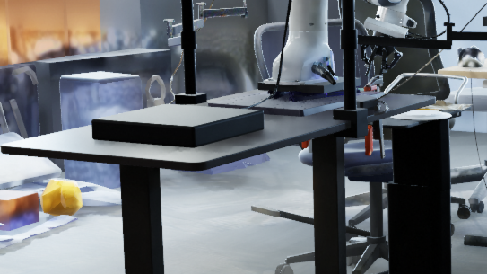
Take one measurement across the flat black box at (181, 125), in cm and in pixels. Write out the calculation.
Actual span: about 40.3 cm
Opposite edges: (92, 120), (260, 131)
Span in pixels = sqrt((260 - 92)^2 + (131 - 120)^2) = 168 px
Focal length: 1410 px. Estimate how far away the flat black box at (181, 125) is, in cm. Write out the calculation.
Distance = focal length * actual span / span in pixels = 1410 * 40.3 / 168 = 338.2 cm
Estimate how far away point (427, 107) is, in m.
4.563
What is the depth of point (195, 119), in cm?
333.7
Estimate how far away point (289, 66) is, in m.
3.914
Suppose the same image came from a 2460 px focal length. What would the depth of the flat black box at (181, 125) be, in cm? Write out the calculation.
Distance = focal length * actual span / span in pixels = 2460 * 40.3 / 168 = 590.1 cm
